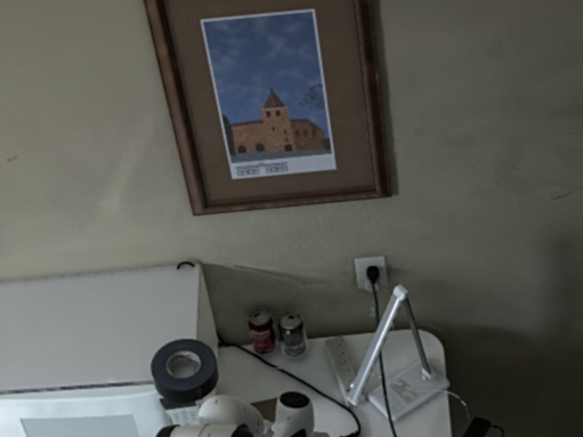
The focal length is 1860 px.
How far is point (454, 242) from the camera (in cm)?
460.5
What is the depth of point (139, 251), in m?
4.54
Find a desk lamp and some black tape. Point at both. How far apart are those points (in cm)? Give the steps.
Desk lamp: at (398, 409), depth ≈ 463.9 cm
Black tape: at (172, 389), depth ≈ 428.1 cm
Difference across the image ≈ 51.4 cm
Depth difference = 463.9 − 428.1 = 35.8 cm
Total distance = √(difference across the image² + depth difference²) = √(51.4² + 35.8²) = 62.6 cm
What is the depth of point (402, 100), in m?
4.21
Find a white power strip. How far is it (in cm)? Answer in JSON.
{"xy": [337, 353], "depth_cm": 474.0}
